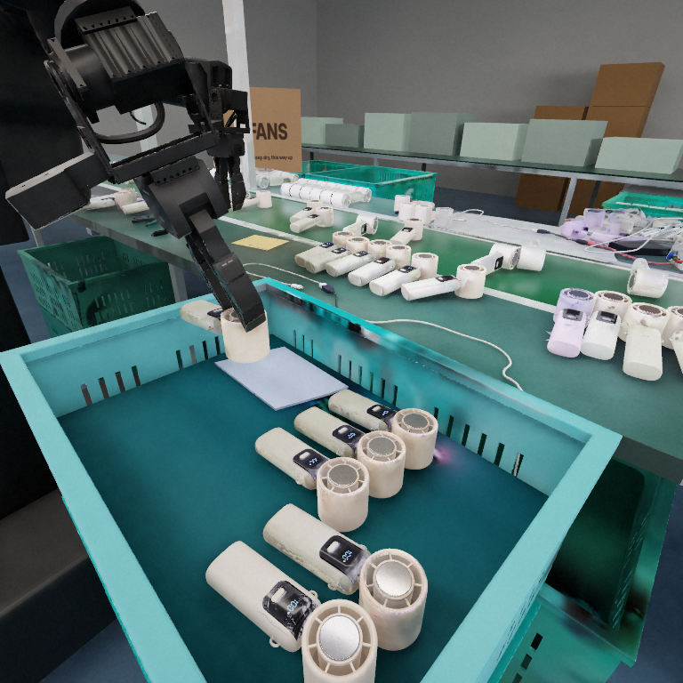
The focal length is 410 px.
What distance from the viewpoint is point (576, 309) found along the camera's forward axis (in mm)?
679

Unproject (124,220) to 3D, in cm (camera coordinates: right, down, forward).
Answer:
(-70.0, -39.1, 130.8)

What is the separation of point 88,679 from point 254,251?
1.02 meters

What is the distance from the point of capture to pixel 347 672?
28.7 cm

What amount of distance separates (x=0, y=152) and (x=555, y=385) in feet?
2.96

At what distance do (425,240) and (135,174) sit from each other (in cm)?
98.2

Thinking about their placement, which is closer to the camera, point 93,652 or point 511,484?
point 511,484

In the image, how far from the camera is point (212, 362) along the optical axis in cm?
72.0

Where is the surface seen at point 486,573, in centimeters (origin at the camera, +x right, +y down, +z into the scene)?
(14.2, 22.7, 39.8)

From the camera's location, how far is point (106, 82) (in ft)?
1.01

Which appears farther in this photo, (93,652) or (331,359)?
(93,652)

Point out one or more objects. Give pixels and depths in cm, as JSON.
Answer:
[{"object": "cream handheld fan", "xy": [285, 613], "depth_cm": 32.1}, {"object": "white fan", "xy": [326, 219], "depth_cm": 130.9}]

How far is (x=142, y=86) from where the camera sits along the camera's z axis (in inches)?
12.79

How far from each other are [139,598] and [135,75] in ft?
1.22

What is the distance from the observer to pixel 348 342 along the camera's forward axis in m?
0.65

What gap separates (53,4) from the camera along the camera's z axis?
0.31m

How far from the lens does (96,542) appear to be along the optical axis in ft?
0.96
